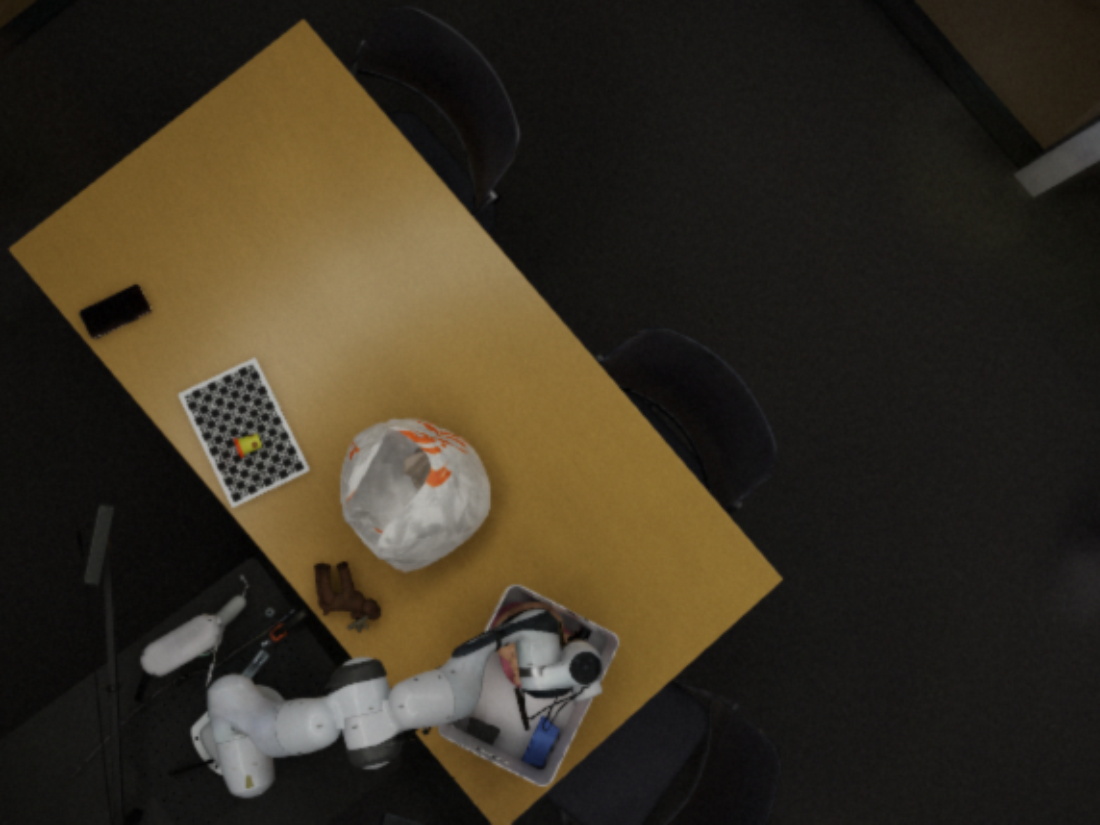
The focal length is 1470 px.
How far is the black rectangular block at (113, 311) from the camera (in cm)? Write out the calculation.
Physical span: about 15.6 cm
Edges: (85, 326), (145, 296)
Span in pixels = sqrt((145 - 85)^2 + (326 - 296)^2) = 67 px
Depth = focal length * physical span / span in pixels = 1470 * 15.6 / 67 = 342.3 cm
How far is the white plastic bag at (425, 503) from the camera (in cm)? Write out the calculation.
Physical span: about 34.0 cm
Edges: (364, 430), (459, 544)
Span in pixels = sqrt((459 - 364)^2 + (544 - 430)^2) = 148 px
Depth = focal length * physical span / span in pixels = 1470 * 34.0 / 148 = 337.7 cm
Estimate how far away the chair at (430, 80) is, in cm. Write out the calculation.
Physical span: about 47.6 cm
Edges: (378, 19), (506, 169)
Span in pixels = sqrt((506 - 378)^2 + (169 - 19)^2) = 197 px
Depth = focal length * physical span / span in pixels = 1470 * 47.6 / 197 = 355.2 cm
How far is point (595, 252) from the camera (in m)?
4.648
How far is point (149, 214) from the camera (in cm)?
354.1
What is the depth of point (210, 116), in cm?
358.1
